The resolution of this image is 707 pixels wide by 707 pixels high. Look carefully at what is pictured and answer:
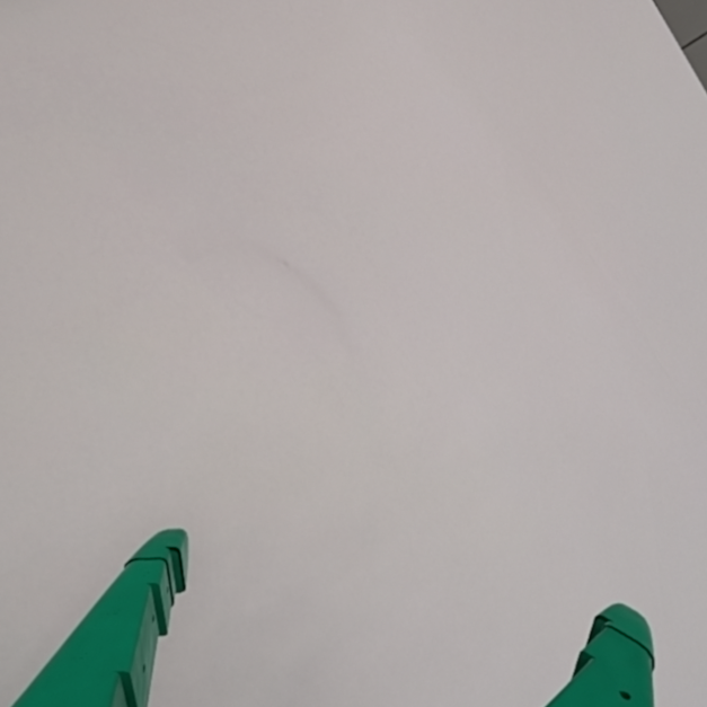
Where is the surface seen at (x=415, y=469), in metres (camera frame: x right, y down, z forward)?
(0.023, 0.044, 0.269)

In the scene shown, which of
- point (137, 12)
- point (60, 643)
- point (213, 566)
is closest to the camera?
point (60, 643)

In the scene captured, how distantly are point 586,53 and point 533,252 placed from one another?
0.124 metres

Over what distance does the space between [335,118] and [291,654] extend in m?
0.200

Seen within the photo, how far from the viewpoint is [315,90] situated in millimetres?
283

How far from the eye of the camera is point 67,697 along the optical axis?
3.85 inches

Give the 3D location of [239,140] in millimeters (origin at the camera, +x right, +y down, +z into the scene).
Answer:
(-42, -77, 258)

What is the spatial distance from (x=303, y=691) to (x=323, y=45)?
9.51 inches

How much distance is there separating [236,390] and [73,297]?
2.37 inches

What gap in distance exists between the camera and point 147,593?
0.119m

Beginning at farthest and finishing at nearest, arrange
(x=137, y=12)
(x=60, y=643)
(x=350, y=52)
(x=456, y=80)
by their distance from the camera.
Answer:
1. (x=456, y=80)
2. (x=350, y=52)
3. (x=137, y=12)
4. (x=60, y=643)

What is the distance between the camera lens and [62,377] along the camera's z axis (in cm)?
20.5

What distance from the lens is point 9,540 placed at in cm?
18.6

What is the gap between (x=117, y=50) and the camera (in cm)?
24.0

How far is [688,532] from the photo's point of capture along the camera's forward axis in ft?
1.137

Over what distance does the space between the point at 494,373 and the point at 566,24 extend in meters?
0.195

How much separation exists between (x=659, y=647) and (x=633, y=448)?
0.088 meters

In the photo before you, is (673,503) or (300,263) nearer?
(300,263)

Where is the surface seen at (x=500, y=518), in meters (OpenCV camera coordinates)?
(0.058, 0.066, 0.286)

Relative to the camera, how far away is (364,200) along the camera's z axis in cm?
28.4

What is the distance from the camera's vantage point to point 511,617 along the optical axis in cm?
27.8

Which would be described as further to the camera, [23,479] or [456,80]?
[456,80]
